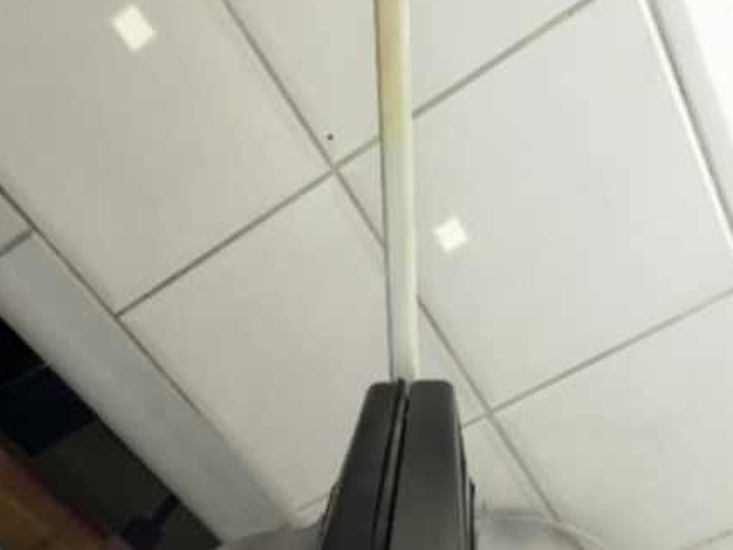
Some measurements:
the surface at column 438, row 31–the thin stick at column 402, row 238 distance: 0.111 meters
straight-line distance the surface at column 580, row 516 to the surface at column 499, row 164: 0.156 meters
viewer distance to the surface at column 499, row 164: 0.147 meters
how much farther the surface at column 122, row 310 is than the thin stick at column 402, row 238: 0.129 meters
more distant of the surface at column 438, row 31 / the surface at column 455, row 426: The surface at column 438, row 31
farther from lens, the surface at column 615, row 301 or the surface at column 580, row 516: The surface at column 580, row 516
